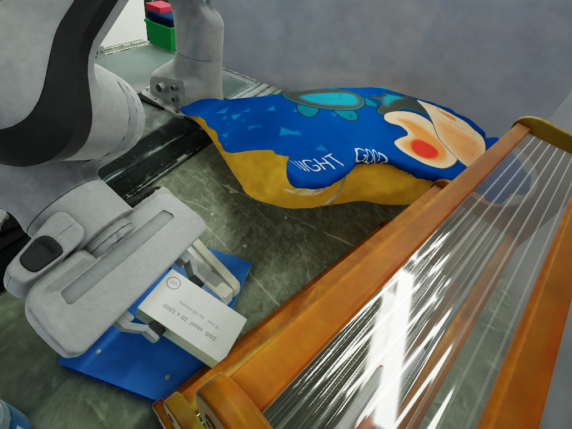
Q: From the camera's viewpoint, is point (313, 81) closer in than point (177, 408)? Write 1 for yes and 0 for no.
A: 0
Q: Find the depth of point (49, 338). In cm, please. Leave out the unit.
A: 27.0
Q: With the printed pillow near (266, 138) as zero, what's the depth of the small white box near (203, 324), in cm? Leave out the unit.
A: -12.7
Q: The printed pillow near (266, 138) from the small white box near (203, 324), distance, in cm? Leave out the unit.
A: 28.1
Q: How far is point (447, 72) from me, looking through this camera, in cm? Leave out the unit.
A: 83.0
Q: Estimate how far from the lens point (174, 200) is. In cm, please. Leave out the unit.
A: 39.6
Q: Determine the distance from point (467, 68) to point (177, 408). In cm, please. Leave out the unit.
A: 95.6
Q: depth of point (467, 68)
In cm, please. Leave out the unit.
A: 80.8
